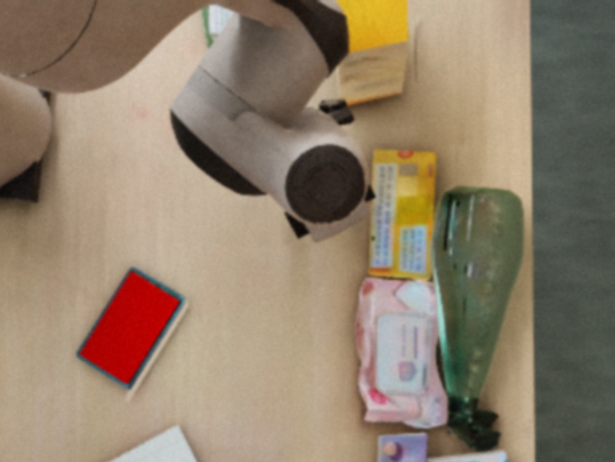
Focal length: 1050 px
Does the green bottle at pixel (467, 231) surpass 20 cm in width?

no

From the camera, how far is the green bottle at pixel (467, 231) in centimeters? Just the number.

113.1

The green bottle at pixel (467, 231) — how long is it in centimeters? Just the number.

23.6

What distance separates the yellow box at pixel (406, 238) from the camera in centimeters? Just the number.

121.1

